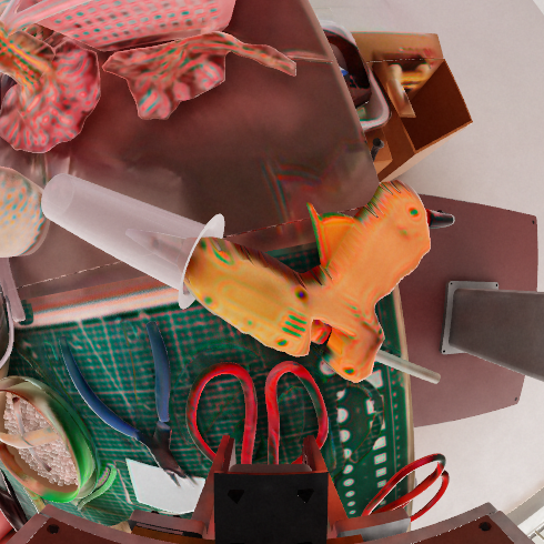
| range the white spool @ (0, 217) to pixel (420, 329) | 72.4 cm |
| camera depth of pixel (238, 326) | 14.9 cm |
| true distance pixel (325, 224) to pixel (238, 326) | 7.2 cm |
